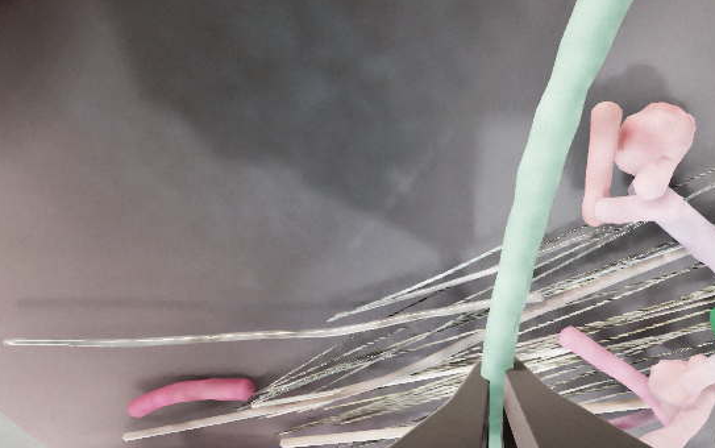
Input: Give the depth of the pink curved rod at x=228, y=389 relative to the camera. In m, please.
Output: That's 0.198 m.
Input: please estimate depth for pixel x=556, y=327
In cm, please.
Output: That's 14.6 cm.
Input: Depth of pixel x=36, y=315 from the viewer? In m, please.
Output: It's about 0.209 m away.
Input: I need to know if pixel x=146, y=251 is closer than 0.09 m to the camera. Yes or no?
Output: No
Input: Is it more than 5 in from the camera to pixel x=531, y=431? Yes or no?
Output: No
